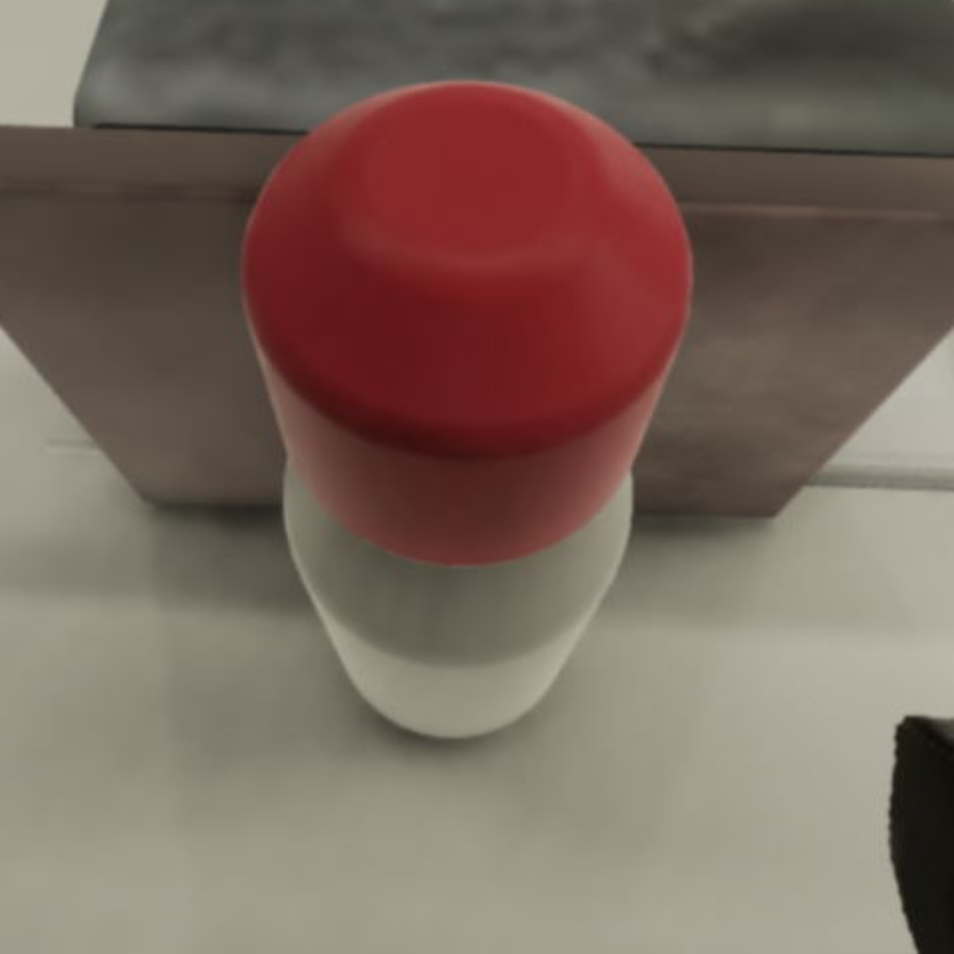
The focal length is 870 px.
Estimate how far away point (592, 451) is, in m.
0.088
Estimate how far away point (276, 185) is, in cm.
9.0
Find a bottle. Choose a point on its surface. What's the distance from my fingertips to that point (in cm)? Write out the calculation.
Where the fingertips would meet: pixel (388, 792), depth: about 7.1 cm
Bottle: pixel (478, 435), depth: about 8.0 cm
Forward = object depth - fingertip depth = 8.0 - 7.1 = 0.9 cm
Right of the fingertips: about 0.7 cm
Down from the fingertips: about -2.9 cm
Straight-line distance = sqrt(forward^2 + right^2 + down^2) = sqrt(0.9^2 + 0.7^2 + (-2.9)^2) = 3.1 cm
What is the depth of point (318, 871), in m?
0.198
